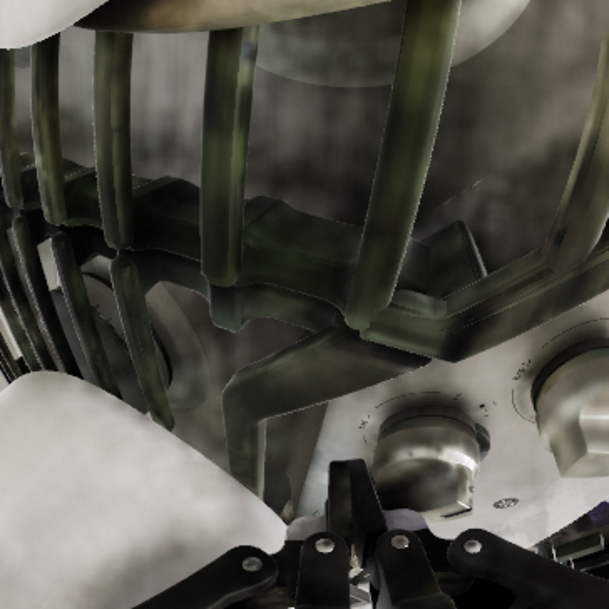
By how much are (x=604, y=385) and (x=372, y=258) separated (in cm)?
8.6

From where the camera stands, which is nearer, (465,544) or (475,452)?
(465,544)

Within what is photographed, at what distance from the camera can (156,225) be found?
8.9 centimetres

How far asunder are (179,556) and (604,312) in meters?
0.158

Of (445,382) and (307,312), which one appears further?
(445,382)

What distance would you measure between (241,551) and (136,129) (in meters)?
0.174

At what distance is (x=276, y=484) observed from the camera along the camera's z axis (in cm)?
28.8

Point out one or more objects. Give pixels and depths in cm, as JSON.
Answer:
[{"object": "stove grate", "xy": [365, 273], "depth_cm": 6.4}]

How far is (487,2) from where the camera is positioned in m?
0.067

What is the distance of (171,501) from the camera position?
9.8 centimetres

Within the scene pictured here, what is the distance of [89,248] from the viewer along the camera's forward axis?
4.18 inches

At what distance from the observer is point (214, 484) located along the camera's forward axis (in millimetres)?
114

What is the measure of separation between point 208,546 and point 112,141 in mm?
125

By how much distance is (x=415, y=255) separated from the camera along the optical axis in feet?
0.278

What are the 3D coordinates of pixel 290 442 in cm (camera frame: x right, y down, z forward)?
(-1.0, 9.8, 23.3)

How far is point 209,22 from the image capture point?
1.50 inches

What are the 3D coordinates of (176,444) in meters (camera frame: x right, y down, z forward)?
(-0.048, 0.054, 0.120)

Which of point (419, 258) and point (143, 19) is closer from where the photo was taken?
point (143, 19)
